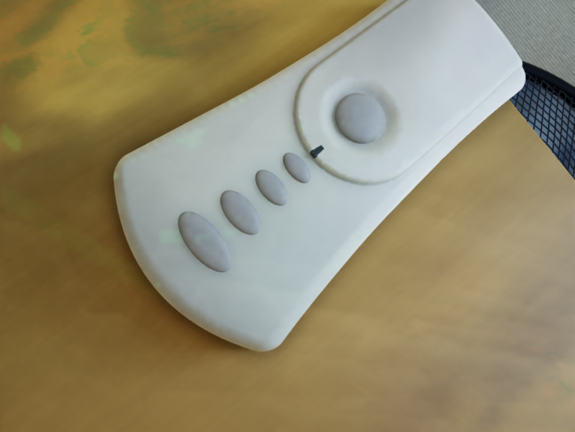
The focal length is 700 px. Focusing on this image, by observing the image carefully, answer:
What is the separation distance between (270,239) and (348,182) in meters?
0.025

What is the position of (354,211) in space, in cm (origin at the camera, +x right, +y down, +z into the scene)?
(1.7, -0.1, 17.5)

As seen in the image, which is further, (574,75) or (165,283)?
(574,75)

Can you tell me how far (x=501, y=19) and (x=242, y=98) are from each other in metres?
1.131

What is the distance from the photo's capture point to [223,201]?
0.167 metres

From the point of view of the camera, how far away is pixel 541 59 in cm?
119.6

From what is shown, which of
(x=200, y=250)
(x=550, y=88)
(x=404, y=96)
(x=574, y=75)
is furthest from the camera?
(x=574, y=75)

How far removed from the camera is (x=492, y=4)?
120.1cm

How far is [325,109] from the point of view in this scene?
0.582 feet

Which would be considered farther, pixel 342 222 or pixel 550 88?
pixel 550 88

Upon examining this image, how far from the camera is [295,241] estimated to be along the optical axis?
0.170 metres

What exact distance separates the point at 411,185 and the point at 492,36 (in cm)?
5.6

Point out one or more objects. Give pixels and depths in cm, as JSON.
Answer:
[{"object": "hamper", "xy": [565, 94], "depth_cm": 70.0}, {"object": "white remote", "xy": [224, 253], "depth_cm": 16.5}]

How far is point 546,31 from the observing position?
1214 mm

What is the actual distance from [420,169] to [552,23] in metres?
1.169

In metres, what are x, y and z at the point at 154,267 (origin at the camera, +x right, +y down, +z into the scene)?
(-0.031, 0.012, 0.165)

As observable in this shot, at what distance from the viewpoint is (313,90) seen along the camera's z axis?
177mm

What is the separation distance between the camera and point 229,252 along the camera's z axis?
16.6 centimetres
